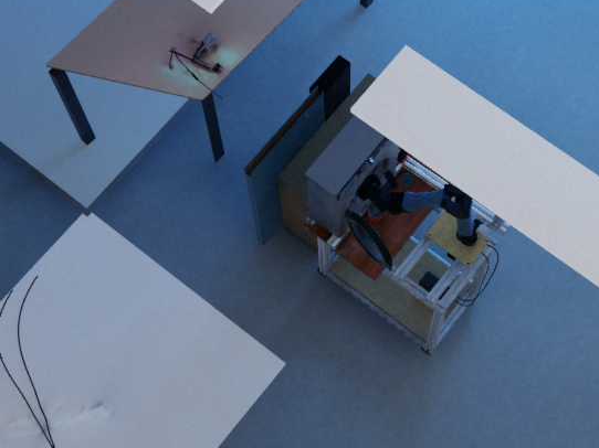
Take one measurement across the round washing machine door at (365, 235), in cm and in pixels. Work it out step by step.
Physical size ≈ 27.3 cm
Edge pixels: (348, 212), (391, 270)
Size in pixels = √((391 − 348)² + (270 − 212)²) = 72 px
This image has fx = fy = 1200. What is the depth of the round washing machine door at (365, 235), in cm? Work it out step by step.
Distance = focal length × physical size ÷ size in pixels = 1200 × 27.3 ÷ 72 = 455.0 cm
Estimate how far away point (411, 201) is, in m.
4.446
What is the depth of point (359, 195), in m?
4.594
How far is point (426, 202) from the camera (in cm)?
440.5
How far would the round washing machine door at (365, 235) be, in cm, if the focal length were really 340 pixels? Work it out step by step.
Distance = focal length × physical size ÷ size in pixels = 340 × 27.3 ÷ 72 = 128.9 cm
